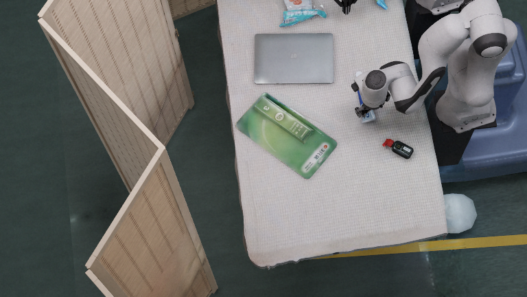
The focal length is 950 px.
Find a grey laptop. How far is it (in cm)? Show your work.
Location: (298, 63)
Endpoints: (254, 59), (333, 58)
Apparent span = sqrt((333 - 254)**2 + (59 - 58)**2) = 79 px
Real span ~ 30.3 cm
Depth = focal length * real span / apparent span = 950 * 30.3 / 79 = 364.4 cm
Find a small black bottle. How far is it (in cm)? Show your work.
Location: (406, 151)
Endpoints: (392, 144), (411, 154)
Apparent span = sqrt((411 - 392)**2 + (154 - 144)**2) = 21 px
Real span ~ 7.9 cm
Depth = focal length * real span / apparent span = 950 * 7.9 / 21 = 357.4 cm
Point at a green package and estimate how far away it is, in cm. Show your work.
Location: (307, 138)
Endpoints: (249, 107), (324, 162)
Apparent span = sqrt((324 - 249)**2 + (162 - 107)**2) = 93 px
Real span ~ 35.6 cm
Depth = focal length * real span / apparent span = 950 * 35.6 / 93 = 363.7 cm
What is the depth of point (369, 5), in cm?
374.7
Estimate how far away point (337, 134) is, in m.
3.56
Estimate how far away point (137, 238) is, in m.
2.70
